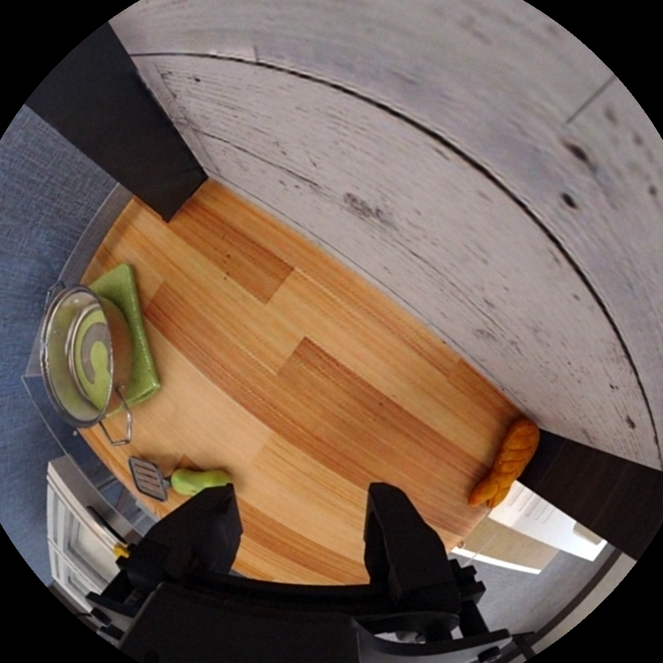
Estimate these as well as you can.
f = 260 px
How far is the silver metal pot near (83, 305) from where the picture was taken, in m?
About 0.144 metres from the camera.

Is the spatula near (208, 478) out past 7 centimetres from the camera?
Yes

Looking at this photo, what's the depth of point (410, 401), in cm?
About 15.8 centimetres from the camera.

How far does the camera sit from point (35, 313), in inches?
Its depth is about 6.2 inches.

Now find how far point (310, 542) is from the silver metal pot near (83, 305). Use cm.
Roughly 25.5 centimetres in a straight line.

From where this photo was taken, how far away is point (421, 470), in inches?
Roughly 6.1 inches.

